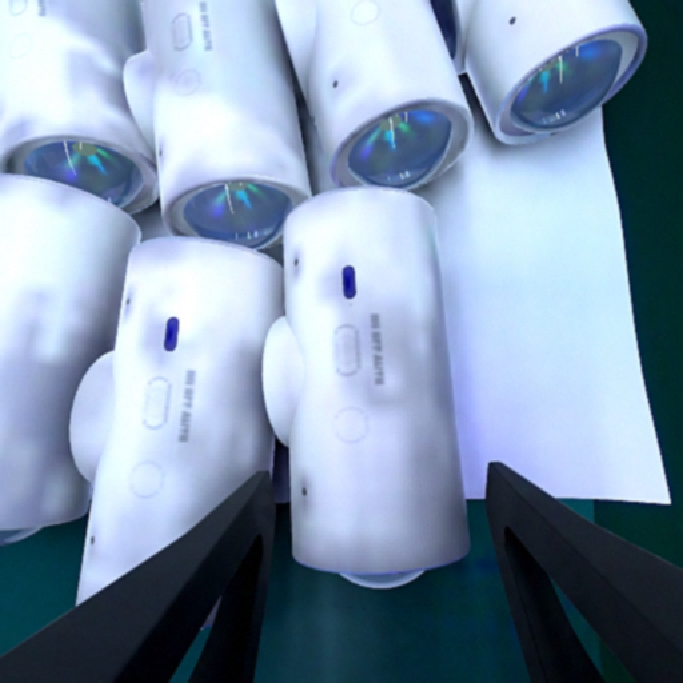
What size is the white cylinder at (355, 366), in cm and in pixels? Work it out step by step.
Physical span ≈ 10.1 cm
Opposite edges: (337, 189), (379, 588)
Apparent span = sqrt((379 - 337)^2 + (588 - 189)^2) = 401 px
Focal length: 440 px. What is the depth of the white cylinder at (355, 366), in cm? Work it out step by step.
Distance from the camera = focal length * physical span / apparent span = 440 * 10.1 / 401 = 11.1 cm
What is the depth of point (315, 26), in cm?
13.7
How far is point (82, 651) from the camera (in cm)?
5.0
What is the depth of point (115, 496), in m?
0.107
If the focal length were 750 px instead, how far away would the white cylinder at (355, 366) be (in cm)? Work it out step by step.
Distance from the camera = focal length * physical span / apparent span = 750 * 10.1 / 401 = 18.9 cm
